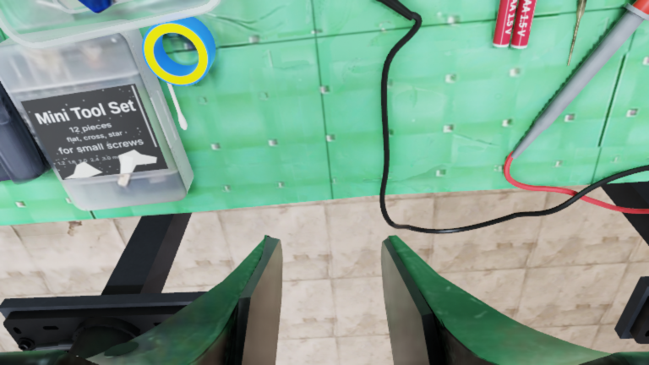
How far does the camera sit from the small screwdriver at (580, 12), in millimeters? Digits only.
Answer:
275
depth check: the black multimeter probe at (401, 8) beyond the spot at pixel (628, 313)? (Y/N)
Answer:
N.
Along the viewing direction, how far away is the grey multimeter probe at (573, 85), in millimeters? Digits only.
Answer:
296
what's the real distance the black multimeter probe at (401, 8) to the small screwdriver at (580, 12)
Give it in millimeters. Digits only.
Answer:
109
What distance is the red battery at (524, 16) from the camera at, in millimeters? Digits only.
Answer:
271
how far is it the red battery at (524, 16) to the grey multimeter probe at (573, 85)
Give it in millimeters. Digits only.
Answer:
61
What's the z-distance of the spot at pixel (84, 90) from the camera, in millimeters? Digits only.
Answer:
284
